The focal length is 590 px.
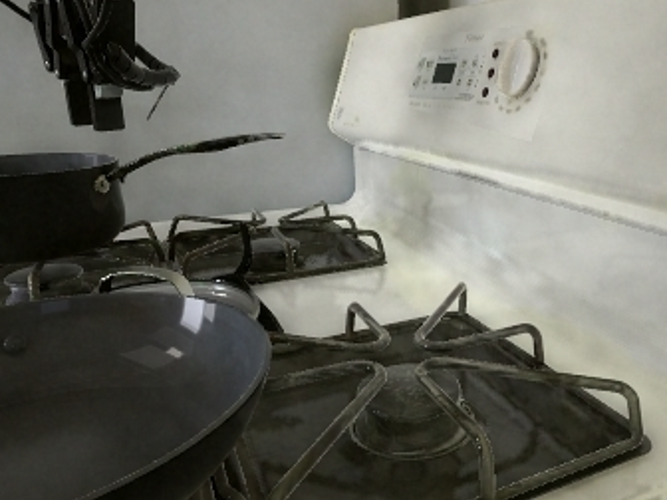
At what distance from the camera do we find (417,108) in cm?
63.8

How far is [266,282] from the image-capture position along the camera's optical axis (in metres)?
0.634

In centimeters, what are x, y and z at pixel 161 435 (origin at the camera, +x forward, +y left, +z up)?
(30.6, 7.8, -8.7)

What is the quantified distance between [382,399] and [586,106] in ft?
0.797

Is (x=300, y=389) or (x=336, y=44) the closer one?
(x=300, y=389)

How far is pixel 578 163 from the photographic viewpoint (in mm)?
386

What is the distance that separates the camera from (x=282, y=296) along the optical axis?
59.6cm

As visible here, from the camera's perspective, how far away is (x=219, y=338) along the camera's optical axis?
0.345 meters

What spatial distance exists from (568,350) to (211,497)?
273 mm

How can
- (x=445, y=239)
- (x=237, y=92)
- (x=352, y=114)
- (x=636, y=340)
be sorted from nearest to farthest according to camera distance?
(x=636, y=340) < (x=445, y=239) < (x=352, y=114) < (x=237, y=92)

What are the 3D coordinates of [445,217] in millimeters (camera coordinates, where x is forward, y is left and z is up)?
(683, -133, 39)

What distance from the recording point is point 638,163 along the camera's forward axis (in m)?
0.336

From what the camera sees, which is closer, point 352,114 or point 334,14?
point 352,114

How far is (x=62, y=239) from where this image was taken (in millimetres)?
606

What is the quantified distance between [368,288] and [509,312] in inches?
5.88

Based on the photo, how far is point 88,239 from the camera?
62.4 cm

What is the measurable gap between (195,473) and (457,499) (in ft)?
0.518
